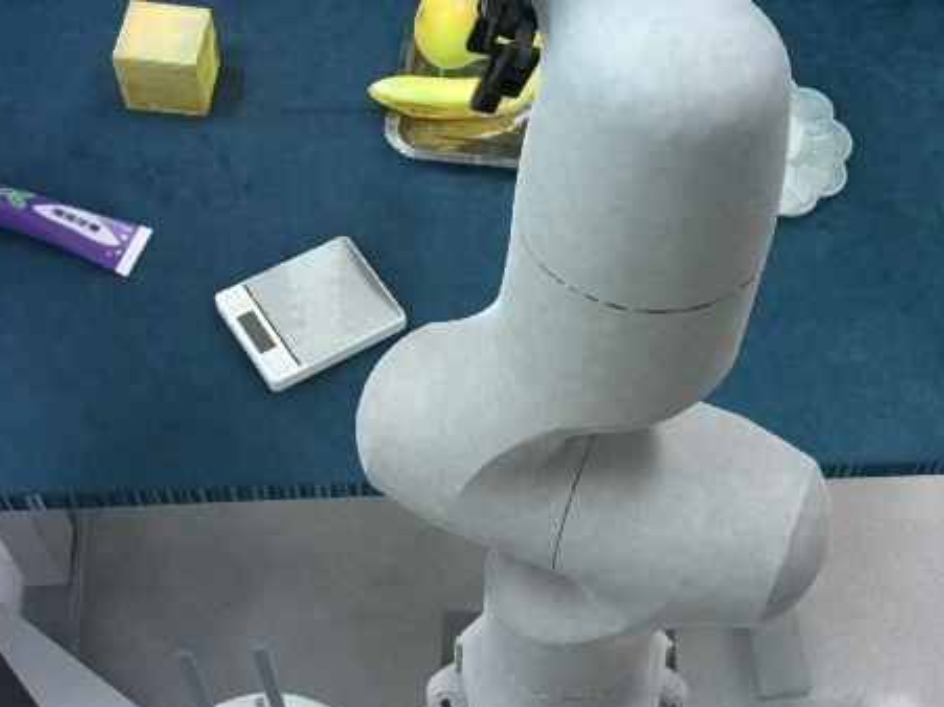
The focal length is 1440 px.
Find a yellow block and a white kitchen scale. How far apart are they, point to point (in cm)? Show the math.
Yellow block: pixel (149, 61), depth ≈ 126.1 cm
White kitchen scale: pixel (338, 287), depth ≈ 121.1 cm
Offset across the image ≈ 26.6 cm
Depth offset = 126.1 − 121.1 = 5.0 cm
Straight-line distance = √(offset across the image² + depth offset²) = √(26.6² + 5.0²) = 27.1 cm
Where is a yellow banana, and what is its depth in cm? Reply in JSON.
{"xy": [448, 99], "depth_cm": 131.7}
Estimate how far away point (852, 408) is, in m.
1.22
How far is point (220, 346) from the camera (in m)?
1.19
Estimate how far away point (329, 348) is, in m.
1.18
